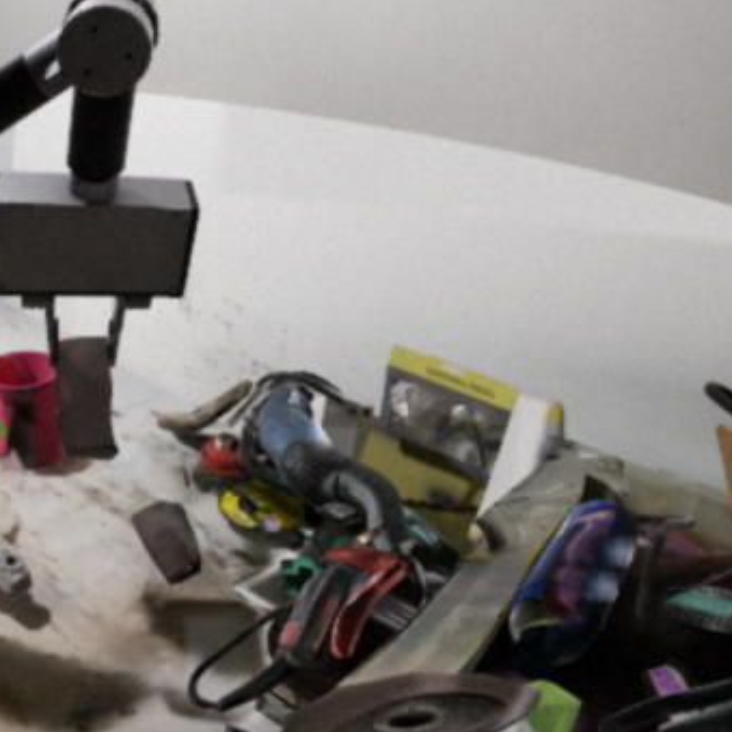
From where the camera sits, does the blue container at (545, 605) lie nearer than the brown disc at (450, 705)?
no
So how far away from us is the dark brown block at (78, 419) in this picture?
~50.7 cm
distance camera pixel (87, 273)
~45.2 cm
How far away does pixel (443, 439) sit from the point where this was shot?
~67.7 cm
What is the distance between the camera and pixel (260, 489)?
~72.2 cm
